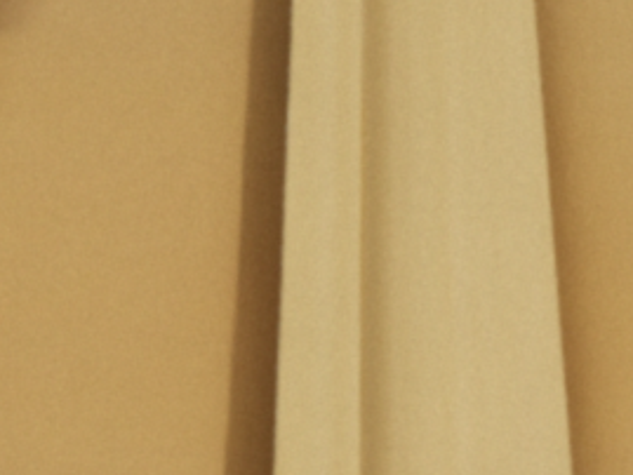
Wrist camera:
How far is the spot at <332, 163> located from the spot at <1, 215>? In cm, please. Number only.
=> 3.0
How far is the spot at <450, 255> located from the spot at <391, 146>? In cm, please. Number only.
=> 1.2
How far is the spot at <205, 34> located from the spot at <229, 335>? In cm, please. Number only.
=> 3.3
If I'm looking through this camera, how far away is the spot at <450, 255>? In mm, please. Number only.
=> 128
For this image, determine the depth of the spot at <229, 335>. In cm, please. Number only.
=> 13.1
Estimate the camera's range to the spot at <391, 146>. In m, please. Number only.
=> 0.135
